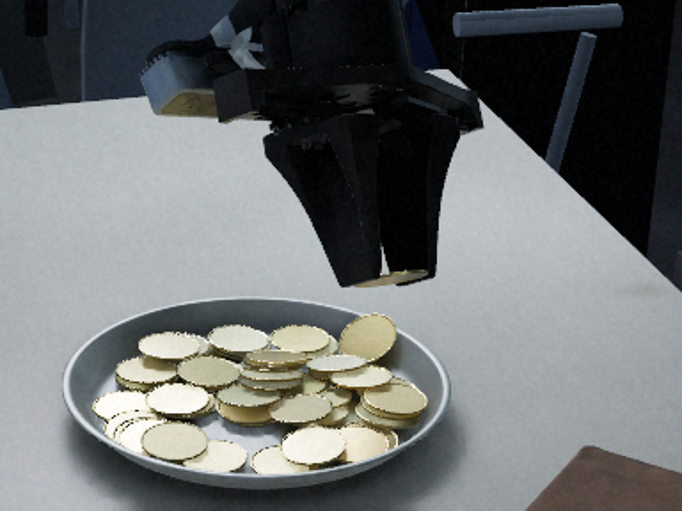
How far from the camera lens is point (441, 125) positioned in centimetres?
83.3

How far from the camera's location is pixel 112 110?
1.378 meters

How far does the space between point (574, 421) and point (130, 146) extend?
46.8 centimetres

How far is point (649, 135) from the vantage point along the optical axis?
2594mm

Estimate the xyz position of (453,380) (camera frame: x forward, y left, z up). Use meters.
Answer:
(1.005, -0.061, -0.068)

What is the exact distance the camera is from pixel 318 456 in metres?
0.909

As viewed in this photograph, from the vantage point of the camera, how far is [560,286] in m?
1.123

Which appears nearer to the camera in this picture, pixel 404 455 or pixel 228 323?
pixel 404 455

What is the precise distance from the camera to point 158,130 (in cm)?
134.4

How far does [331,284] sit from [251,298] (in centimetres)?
7.8

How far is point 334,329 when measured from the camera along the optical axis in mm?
1038

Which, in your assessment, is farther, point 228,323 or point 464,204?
point 464,204

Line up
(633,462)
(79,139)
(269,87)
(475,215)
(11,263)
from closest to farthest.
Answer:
(633,462)
(269,87)
(11,263)
(475,215)
(79,139)

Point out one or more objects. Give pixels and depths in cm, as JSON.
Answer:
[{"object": "gold coin", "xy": [420, 274], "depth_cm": 81.9}]

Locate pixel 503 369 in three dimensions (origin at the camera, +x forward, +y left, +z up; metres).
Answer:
(1.019, -0.090, -0.063)

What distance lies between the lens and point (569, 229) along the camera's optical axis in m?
1.205

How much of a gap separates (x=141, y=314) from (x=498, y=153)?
393mm

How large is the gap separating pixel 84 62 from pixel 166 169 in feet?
4.289
